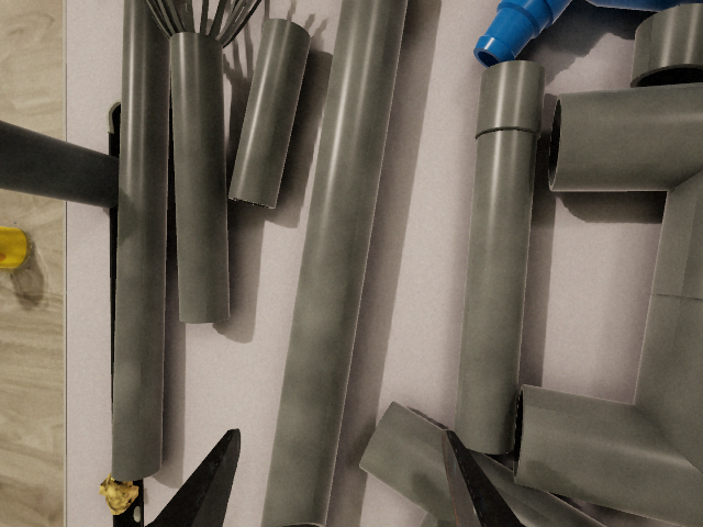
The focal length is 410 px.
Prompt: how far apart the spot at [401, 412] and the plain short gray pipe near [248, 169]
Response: approximately 116 mm

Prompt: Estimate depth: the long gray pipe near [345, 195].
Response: approximately 154 mm

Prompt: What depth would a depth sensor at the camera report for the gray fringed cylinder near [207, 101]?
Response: approximately 175 mm

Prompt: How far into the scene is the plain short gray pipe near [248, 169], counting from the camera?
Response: approximately 174 mm

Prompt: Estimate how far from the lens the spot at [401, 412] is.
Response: approximately 153 mm

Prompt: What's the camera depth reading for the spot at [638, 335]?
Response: approximately 143 mm

